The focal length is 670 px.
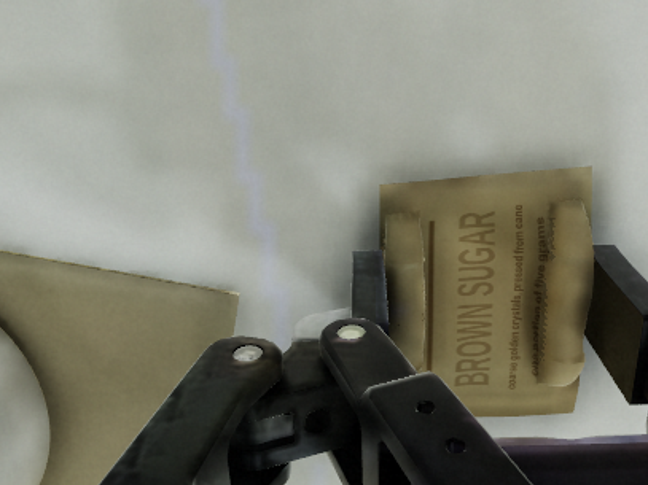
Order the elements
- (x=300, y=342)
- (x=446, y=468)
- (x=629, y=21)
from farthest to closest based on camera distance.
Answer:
(x=629, y=21) → (x=300, y=342) → (x=446, y=468)

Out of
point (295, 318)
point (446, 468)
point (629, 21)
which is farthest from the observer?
point (295, 318)

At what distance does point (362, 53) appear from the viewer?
15.7 centimetres

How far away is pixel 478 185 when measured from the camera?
15.9cm

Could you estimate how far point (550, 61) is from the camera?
0.15m

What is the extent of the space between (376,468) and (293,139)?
0.286 feet

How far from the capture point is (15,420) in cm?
16.2

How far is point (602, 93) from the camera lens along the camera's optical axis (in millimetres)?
156

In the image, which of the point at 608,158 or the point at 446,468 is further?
the point at 608,158

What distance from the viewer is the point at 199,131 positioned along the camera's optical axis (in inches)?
6.43

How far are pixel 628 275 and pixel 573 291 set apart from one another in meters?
0.01

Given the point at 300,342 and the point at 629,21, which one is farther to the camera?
the point at 629,21

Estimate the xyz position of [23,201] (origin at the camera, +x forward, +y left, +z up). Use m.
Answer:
(0.170, 0.073, 0.010)

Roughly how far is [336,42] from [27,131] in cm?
7.6

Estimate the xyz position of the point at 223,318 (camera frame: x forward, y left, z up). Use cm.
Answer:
(17.3, 2.5, -2.0)

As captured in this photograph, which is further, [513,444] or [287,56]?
[287,56]

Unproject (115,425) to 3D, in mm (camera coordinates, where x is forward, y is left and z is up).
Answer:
(184, 56, -49)

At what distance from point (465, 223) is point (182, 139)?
0.233ft

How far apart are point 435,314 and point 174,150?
7.5 centimetres

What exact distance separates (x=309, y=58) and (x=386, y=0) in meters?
0.02

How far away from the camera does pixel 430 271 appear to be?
16.4cm

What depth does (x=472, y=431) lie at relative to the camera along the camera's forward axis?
0.289 ft

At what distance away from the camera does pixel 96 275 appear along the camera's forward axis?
6.77 inches
